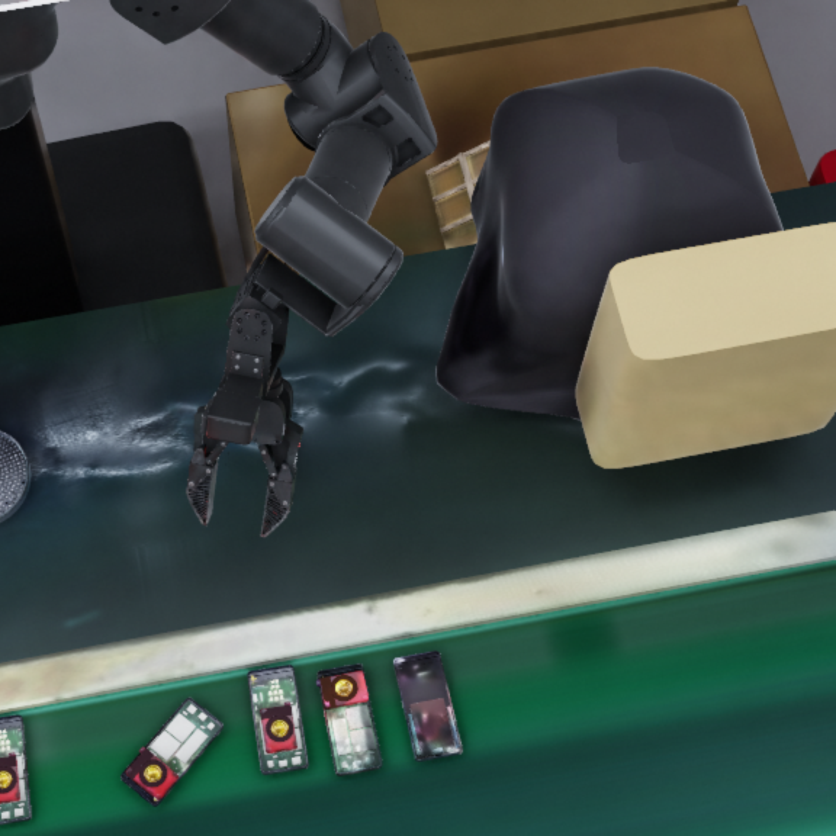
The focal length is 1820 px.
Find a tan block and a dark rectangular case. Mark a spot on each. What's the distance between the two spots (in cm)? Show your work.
Tan block: at (706, 373), depth ≈ 173.5 cm
Dark rectangular case: at (434, 739), depth ≈ 188.7 cm
Gap in the image plane ≈ 45.0 cm
Depth gap = 188.7 - 173.5 = 15.2 cm
Total distance = √(gap in the image plane² + depth gap²) = √(45.0² + 15.2²) = 47.5 cm
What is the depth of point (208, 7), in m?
1.667
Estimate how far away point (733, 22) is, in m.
2.730
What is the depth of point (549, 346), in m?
1.907
